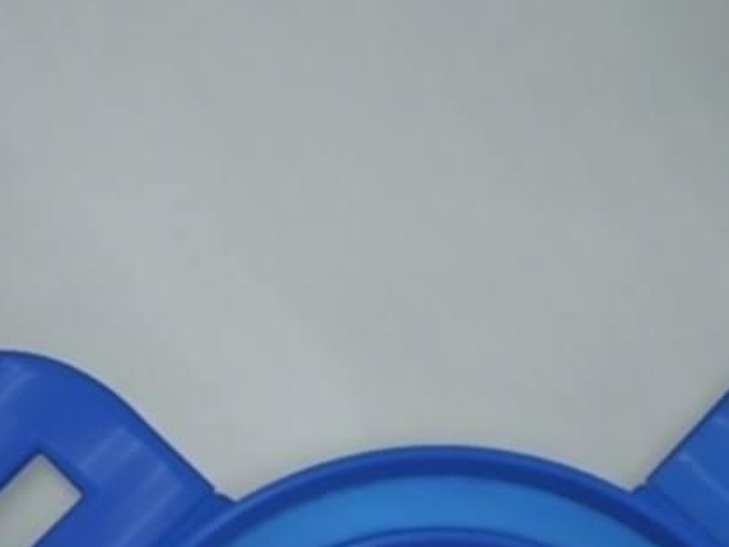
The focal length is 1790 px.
<question>Distance from the surface at (55, 169) to the surface at (645, 447)?</question>
<answer>about 58 mm</answer>
<question>The surface at (130, 125) — depth?</question>
<answer>about 163 mm</answer>
<question>Give me the depth of the surface at (55, 169).</question>
<answer>about 161 mm</answer>
<question>Could you work out the distance between the surface at (151, 394) and the surface at (238, 111)?</question>
<answer>about 27 mm</answer>
<question>The surface at (50, 4) is how far from the camera?</question>
<answer>about 167 mm</answer>
<question>From the camera's point of view, is the surface at (151, 394) more than 80 mm away?</question>
<answer>yes</answer>
